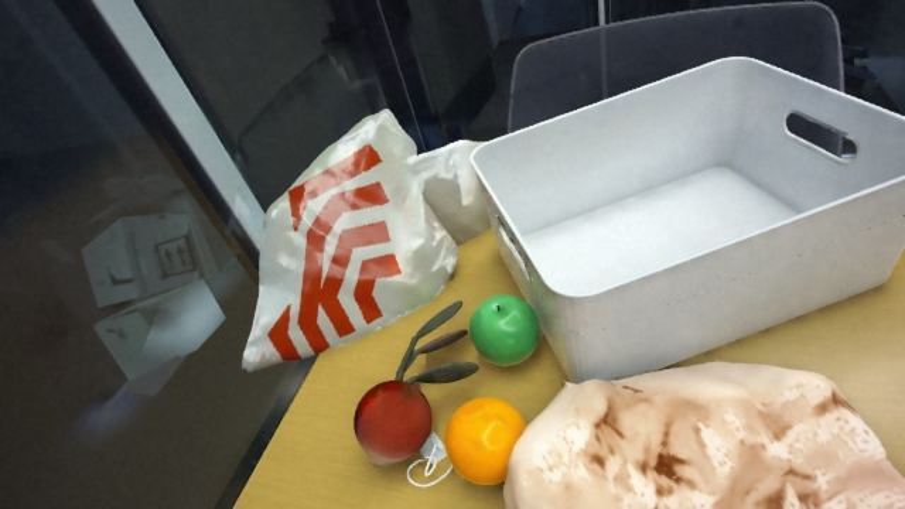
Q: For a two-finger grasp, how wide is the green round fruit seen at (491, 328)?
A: about 7.7 cm
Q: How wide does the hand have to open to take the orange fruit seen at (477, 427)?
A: about 6.5 cm
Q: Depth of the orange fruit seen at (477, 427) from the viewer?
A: about 43.3 cm
